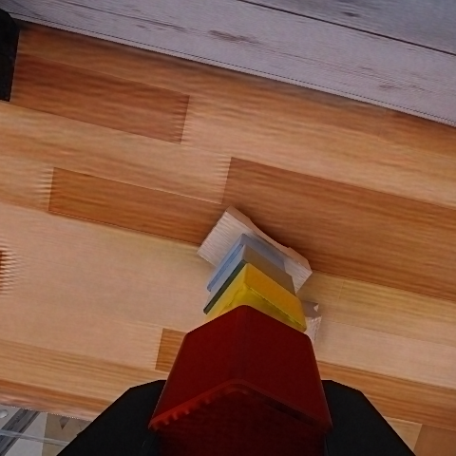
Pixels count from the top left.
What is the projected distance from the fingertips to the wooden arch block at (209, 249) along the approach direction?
5.1 inches.
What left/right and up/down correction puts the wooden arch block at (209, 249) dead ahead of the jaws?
Left: 1.1 inches, up: 0.4 inches.
